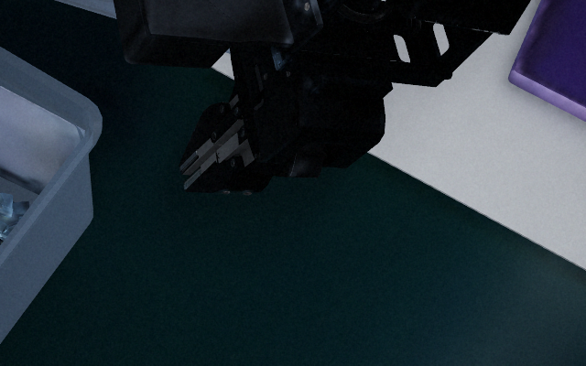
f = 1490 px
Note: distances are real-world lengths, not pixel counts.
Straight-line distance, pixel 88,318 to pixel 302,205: 15 centimetres.
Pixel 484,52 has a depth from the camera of 98 centimetres.
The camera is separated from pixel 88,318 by 89 centimetres.
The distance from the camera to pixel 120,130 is 94 centimetres.
